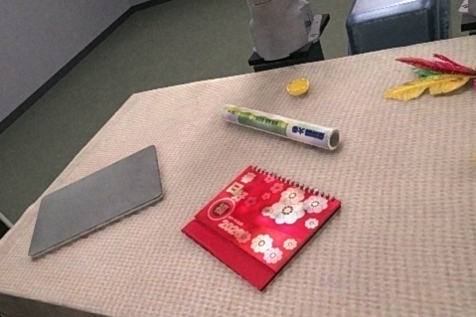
**Question:** Not the length, the width: how wide is the red rectangular stationery at x=257, y=234? A rough figure will do.
**Answer:** 18 cm.

**Question:** How far does the camera sit from the colourful feather shuttlecock at x=440, y=79? A rough figure will do.
**Answer:** 74 cm.

**Question:** The grey laptop at x=124, y=181 to the red rectangular stationery at x=257, y=234, how far? A rough figure will do.
**Answer:** 39 cm.

